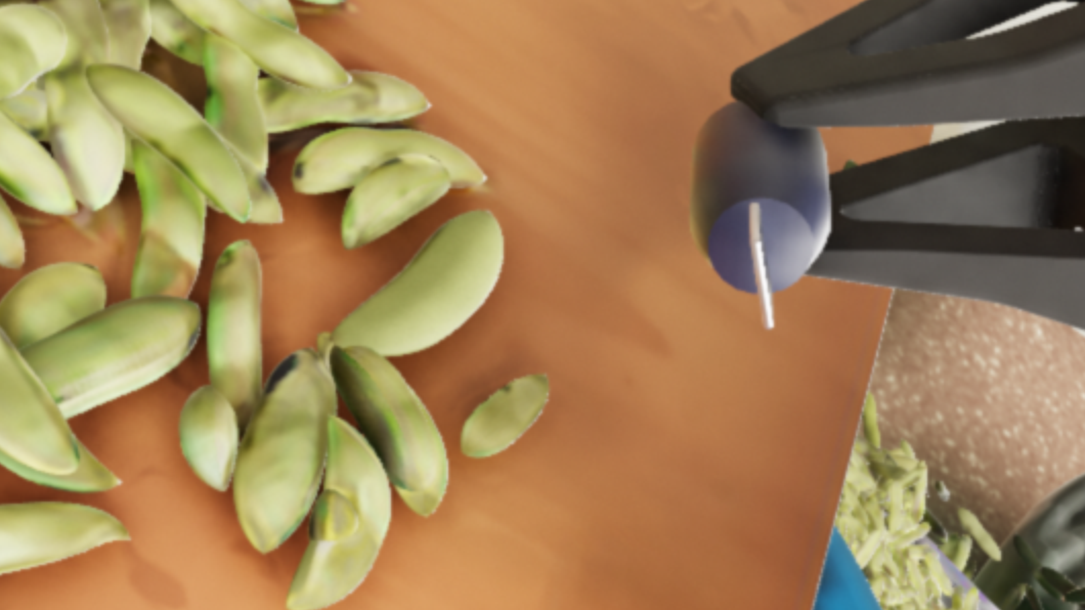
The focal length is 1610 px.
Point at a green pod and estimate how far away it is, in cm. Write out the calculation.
Location: (451, 283)
Edge pixels: (403, 270), (458, 327)
Size in pixels = sqrt((458 - 403)**2 + (327 - 270)**2) = 79 px
True size ~ 1.5 cm
Depth = focal length * true size / size in pixels = 1610 * 1.5 / 79 = 30.6 cm
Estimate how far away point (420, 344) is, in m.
0.30
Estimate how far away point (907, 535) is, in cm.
111.7
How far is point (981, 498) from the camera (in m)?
1.54
